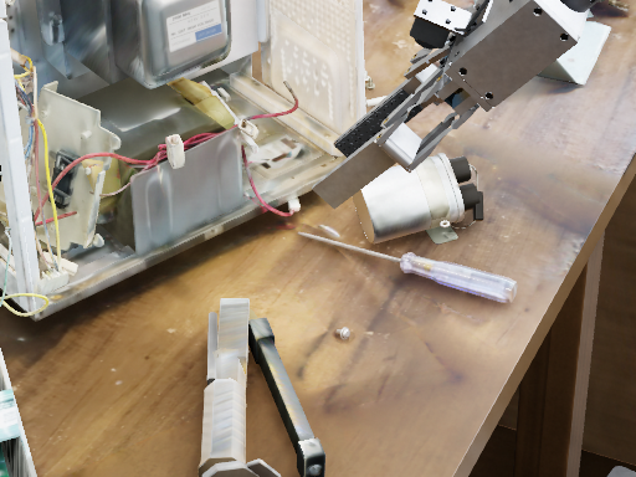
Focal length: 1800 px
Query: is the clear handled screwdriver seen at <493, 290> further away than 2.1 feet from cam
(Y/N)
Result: Y
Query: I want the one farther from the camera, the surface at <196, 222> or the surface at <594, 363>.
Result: the surface at <594, 363>
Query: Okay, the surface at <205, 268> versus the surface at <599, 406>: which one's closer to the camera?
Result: the surface at <205, 268>
